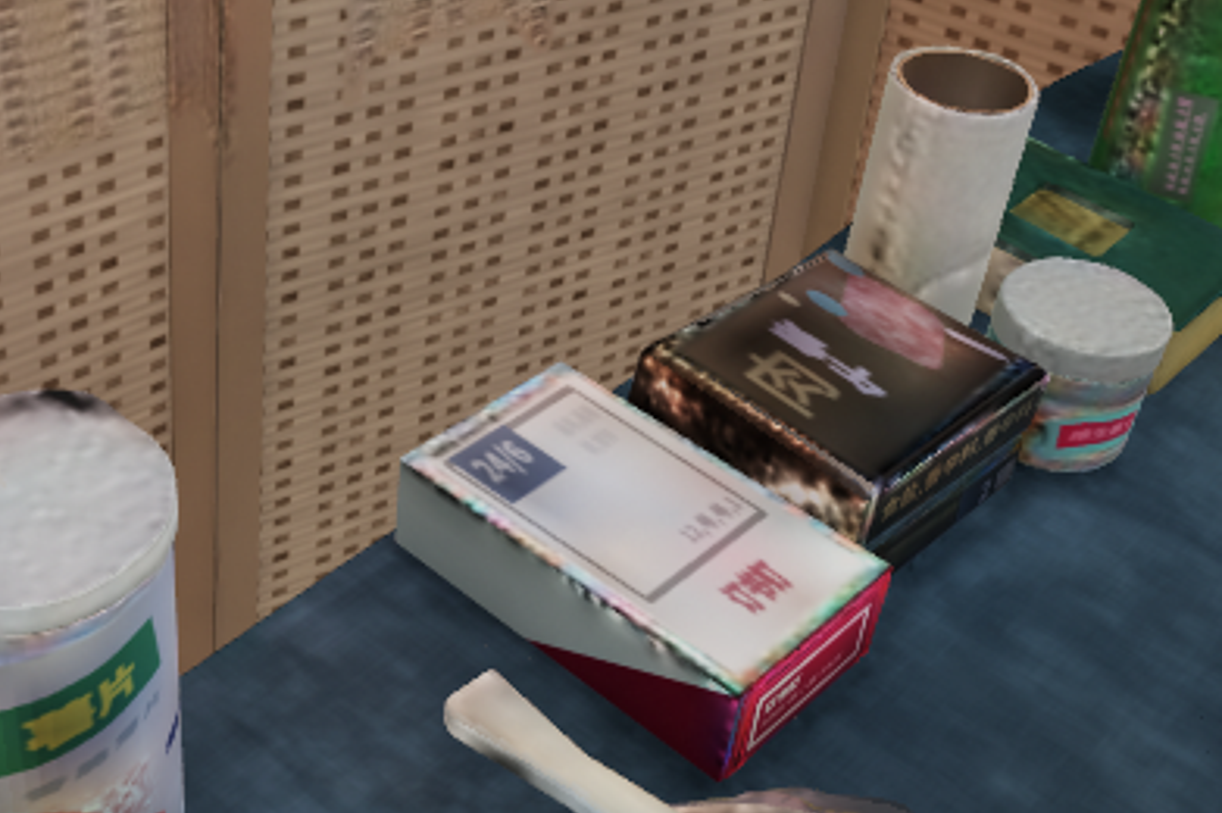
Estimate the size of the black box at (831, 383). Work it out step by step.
Actual size: about 8.9 cm
Edges: (712, 310), (971, 469)
Size in the image = sqrt((971 - 712)^2 + (469 - 310)^2) = 304 px
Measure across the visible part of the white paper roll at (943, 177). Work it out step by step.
Actual size: about 4.6 cm
Edges: (869, 155), (1009, 198)
Size in the image = sqrt((1009 - 869)^2 + (198 - 155)^2) = 146 px
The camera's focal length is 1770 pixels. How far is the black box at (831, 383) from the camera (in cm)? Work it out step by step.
Depth = focal length * actual size / size in the image = 1770 * 8.9 / 304 = 51.8 cm
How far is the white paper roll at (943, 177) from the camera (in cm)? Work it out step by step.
Depth = focal length * actual size / size in the image = 1770 * 4.6 / 146 = 55.8 cm
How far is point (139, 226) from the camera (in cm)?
101.9
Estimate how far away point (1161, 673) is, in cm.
49.8
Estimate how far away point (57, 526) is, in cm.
33.7
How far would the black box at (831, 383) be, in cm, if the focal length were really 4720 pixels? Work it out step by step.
Depth = focal length * actual size / size in the image = 4720 * 8.9 / 304 = 138.2 cm
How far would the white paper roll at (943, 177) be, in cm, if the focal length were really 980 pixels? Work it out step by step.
Depth = focal length * actual size / size in the image = 980 * 4.6 / 146 = 30.9 cm
